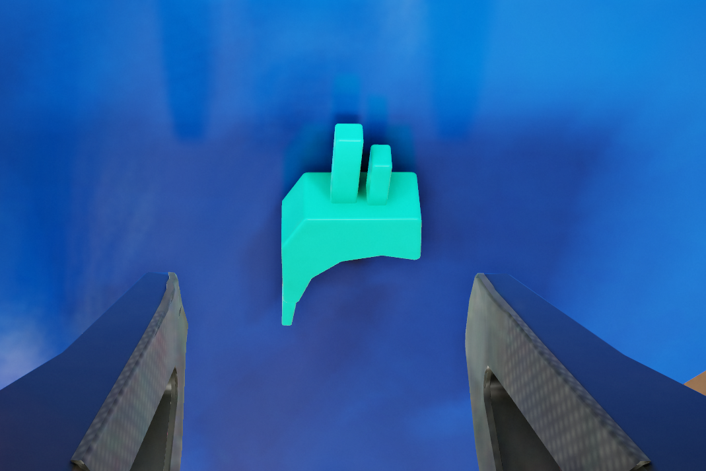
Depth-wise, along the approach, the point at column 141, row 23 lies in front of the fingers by 0.9cm.
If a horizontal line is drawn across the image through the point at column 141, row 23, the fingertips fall below it.
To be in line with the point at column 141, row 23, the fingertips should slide 2.5cm left.
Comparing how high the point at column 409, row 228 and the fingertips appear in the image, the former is higher.
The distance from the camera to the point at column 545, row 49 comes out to 12.8cm.
